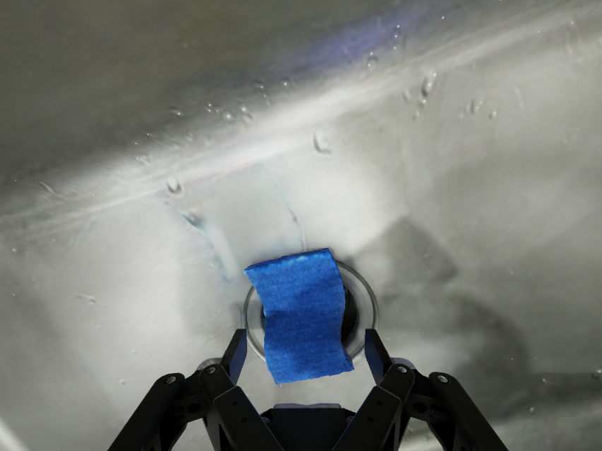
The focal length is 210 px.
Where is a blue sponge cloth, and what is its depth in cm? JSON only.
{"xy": [315, 329], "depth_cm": 17.0}
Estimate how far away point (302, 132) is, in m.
0.142
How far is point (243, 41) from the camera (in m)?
0.102
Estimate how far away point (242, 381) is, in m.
0.205
